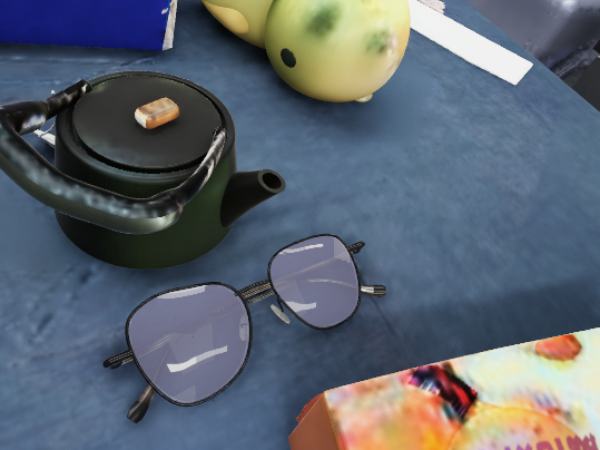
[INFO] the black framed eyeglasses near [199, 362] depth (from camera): 195 millimetres
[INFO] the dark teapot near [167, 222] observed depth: 160 millimetres
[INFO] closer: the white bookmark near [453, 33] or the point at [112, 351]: the point at [112, 351]
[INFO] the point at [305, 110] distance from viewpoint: 342 millimetres
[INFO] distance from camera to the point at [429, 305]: 256 millimetres
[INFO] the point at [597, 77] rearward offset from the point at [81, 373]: 368 millimetres
